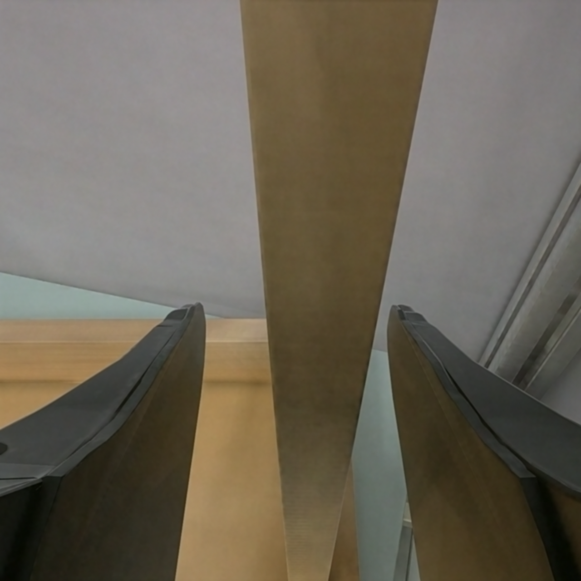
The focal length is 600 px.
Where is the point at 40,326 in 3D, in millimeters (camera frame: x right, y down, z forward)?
(-140, 20, 334)

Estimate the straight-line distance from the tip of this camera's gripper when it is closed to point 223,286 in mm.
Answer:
235

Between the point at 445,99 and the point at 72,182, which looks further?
the point at 72,182

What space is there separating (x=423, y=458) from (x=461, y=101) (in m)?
0.156

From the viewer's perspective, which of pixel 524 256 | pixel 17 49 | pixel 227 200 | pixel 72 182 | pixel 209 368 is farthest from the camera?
pixel 209 368

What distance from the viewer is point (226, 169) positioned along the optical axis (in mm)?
285

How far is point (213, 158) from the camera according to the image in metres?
0.281

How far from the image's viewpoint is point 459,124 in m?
0.231

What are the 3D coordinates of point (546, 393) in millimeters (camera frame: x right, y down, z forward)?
(137, 55, 320)

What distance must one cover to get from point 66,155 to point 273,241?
27.2 cm

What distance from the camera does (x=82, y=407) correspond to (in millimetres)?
86

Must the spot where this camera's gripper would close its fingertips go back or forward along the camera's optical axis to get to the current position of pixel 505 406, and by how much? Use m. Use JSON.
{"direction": "back", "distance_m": 0.052}

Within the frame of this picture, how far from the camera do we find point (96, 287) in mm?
413

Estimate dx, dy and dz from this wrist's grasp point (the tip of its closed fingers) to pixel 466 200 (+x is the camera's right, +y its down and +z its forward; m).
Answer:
(0.075, -0.040, 0.123)

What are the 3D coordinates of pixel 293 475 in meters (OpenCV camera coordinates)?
(0.001, 0.040, 0.130)

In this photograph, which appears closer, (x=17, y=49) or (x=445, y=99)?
(x=445, y=99)

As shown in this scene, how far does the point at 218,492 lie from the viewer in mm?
329

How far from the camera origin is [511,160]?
239mm

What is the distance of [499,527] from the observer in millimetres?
73

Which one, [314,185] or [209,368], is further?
[209,368]

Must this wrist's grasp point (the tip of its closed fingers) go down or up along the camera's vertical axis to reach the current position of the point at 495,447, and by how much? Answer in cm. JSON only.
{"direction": "down", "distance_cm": 1.8}

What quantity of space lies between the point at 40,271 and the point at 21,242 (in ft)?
0.102

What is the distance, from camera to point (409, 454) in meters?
0.124

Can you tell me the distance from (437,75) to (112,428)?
0.607 ft

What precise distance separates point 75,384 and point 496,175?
0.886ft

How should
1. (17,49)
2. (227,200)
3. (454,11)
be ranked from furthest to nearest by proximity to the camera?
(227,200) > (17,49) > (454,11)

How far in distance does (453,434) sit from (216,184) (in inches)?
8.87
